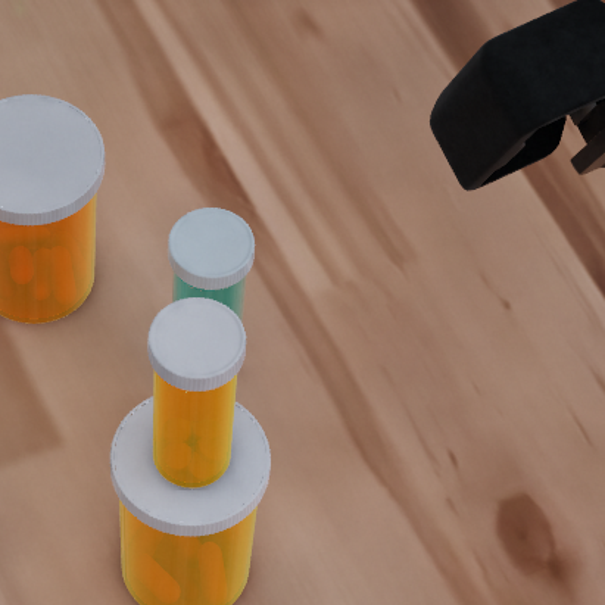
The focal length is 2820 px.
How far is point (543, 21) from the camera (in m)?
0.72
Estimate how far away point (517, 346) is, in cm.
90.6
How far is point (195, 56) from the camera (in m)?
0.97
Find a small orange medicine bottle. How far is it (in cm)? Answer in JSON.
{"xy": [199, 418], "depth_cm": 76.6}
